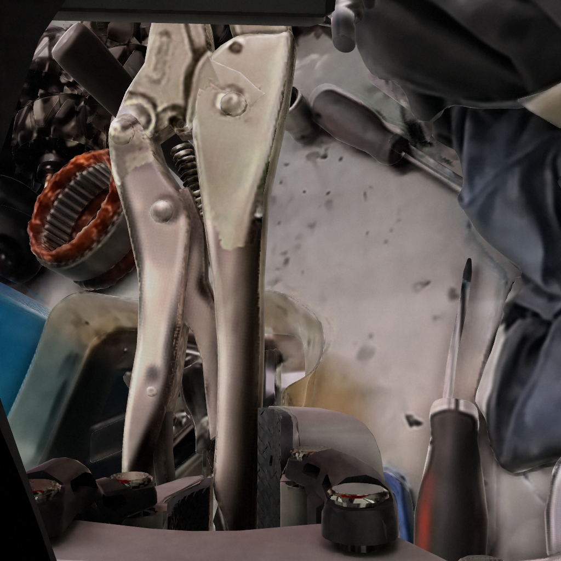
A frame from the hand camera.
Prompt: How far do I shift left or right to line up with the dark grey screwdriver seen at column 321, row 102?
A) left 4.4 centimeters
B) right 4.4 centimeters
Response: B

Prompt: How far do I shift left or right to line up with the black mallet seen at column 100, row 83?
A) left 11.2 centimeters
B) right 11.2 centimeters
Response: A

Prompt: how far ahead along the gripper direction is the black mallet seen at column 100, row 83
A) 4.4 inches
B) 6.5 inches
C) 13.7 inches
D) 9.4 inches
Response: D

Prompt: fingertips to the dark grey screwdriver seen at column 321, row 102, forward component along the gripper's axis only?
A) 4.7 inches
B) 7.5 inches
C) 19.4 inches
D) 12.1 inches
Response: D

